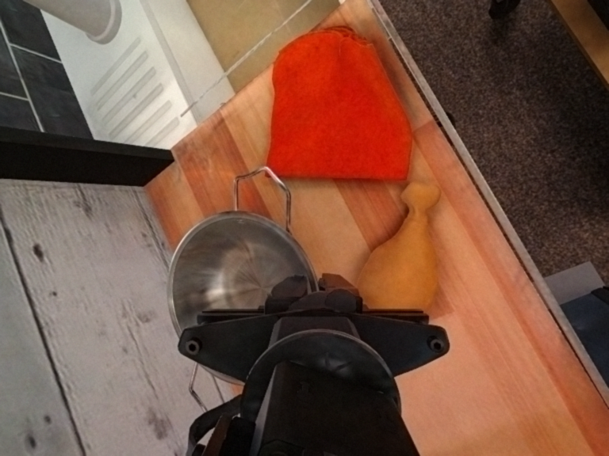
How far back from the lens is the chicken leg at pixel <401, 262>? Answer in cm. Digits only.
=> 20
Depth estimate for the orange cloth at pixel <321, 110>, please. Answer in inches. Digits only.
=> 9
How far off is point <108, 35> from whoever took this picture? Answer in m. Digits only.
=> 0.33
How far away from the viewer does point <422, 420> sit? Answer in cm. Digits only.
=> 23
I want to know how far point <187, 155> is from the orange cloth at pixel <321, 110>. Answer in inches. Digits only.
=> 5
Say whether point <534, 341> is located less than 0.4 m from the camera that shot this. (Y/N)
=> Y
